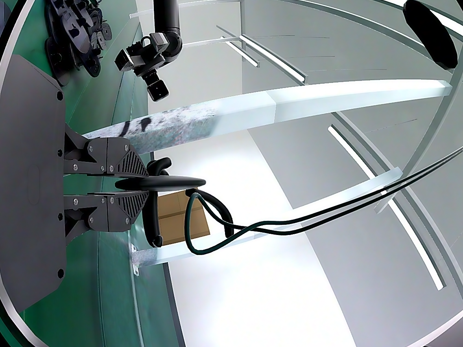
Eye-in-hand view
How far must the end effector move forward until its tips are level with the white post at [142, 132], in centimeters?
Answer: 8.0
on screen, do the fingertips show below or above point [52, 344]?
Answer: above
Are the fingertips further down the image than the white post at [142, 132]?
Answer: yes
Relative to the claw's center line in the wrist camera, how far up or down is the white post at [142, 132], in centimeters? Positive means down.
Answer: -7.1
